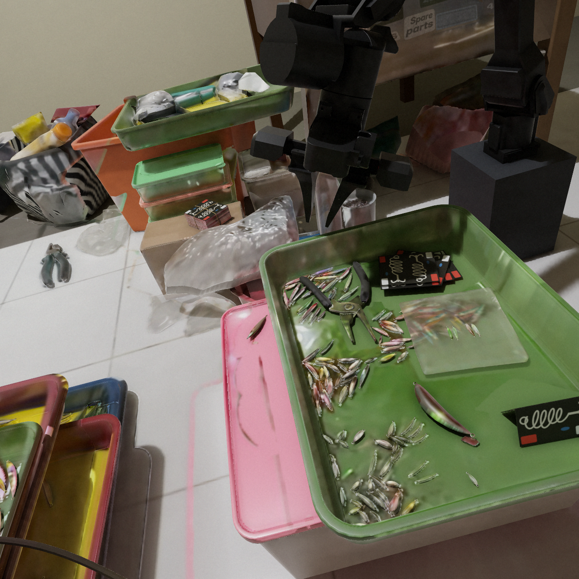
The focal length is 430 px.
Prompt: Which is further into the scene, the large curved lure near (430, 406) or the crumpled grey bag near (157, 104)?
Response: the crumpled grey bag

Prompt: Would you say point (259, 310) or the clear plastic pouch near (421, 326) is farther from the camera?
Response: point (259, 310)

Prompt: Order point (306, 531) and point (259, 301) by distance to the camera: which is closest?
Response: point (306, 531)

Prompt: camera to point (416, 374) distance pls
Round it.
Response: 0.43 m

